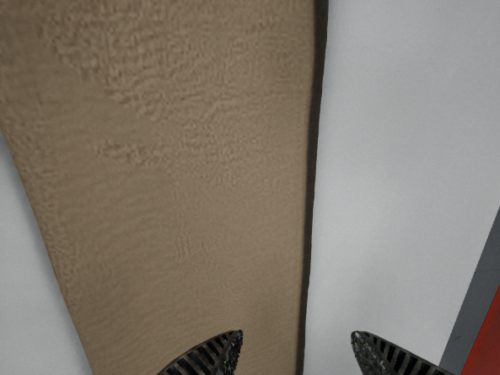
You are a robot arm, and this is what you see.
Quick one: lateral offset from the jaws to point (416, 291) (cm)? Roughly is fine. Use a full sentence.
In the left-right direction, point (416, 291) is displaced from the claw by 14 cm right.
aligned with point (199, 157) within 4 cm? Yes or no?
no
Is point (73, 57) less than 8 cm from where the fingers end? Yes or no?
no
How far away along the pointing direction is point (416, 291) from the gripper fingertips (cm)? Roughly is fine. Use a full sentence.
The forward distance from the fingertips along the approach axis to point (416, 291) is 16 cm.
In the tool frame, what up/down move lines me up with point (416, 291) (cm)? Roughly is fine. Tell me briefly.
You'd move 12 cm down.
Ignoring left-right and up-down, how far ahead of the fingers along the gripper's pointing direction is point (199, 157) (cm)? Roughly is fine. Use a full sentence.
The approach depth from the fingertips to point (199, 157) is about 9 cm.
